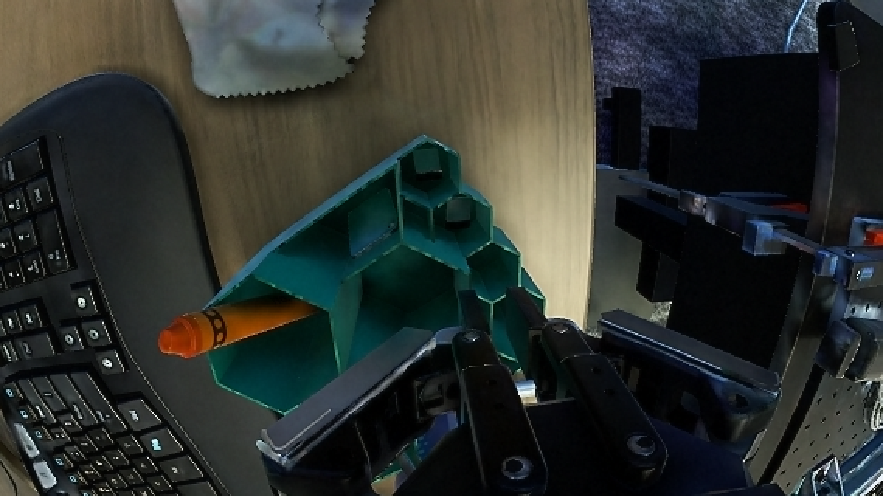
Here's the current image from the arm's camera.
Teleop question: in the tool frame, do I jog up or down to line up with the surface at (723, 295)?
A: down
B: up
A
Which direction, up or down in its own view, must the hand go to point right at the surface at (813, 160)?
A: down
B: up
B
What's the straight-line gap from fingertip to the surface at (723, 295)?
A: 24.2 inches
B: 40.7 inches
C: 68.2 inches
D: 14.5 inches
D
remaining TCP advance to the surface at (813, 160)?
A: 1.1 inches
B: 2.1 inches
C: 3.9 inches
C
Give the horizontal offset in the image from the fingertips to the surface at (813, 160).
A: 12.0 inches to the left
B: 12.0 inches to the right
B
